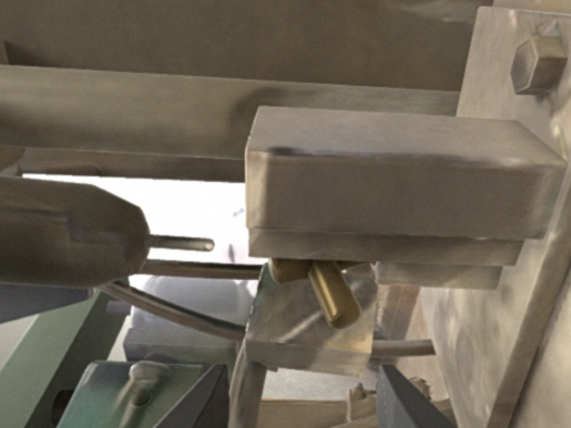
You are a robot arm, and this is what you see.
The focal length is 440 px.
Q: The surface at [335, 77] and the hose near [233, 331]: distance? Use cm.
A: 18.8
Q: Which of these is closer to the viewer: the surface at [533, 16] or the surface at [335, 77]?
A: surface at [533, 16]
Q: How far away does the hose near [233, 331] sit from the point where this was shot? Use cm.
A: 29.6
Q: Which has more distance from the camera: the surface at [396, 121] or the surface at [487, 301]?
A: surface at [487, 301]
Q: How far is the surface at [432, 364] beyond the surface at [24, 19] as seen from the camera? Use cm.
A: 129.4
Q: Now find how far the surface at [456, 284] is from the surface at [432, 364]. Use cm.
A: 160.9
